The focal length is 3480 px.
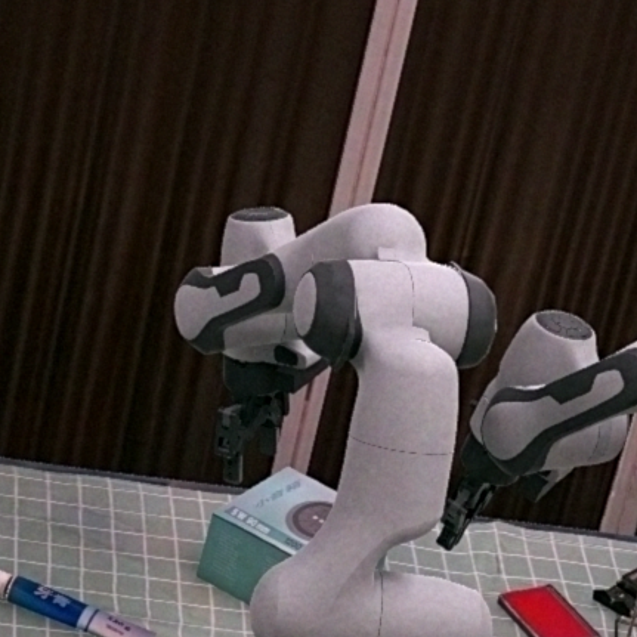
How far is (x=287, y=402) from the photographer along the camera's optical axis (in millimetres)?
4280

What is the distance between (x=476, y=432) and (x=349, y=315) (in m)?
0.484

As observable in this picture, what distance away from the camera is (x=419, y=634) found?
3621 millimetres

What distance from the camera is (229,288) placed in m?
3.933

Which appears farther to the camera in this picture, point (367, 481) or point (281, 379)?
point (281, 379)

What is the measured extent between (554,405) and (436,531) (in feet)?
2.193

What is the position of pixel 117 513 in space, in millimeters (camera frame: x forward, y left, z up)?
(4381, 253, -246)

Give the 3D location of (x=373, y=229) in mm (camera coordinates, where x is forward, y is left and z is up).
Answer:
(3730, -58, 95)

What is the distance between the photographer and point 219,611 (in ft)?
13.898

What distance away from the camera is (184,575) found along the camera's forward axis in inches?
168.84

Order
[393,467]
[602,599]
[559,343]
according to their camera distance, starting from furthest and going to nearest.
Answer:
[602,599], [559,343], [393,467]

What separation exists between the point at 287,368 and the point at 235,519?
0.737ft

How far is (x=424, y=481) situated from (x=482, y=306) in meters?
0.209

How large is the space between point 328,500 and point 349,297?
0.740 m

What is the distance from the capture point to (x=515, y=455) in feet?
12.795

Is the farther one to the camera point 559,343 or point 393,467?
point 559,343

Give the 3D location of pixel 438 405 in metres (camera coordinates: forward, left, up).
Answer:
(3.593, -0.123, -0.090)

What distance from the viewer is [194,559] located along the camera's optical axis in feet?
14.189

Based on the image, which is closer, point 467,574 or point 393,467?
point 393,467

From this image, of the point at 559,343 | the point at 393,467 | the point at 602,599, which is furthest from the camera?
the point at 602,599

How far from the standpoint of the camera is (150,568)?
4288mm

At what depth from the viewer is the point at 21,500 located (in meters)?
4.364

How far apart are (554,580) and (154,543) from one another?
20.48 inches
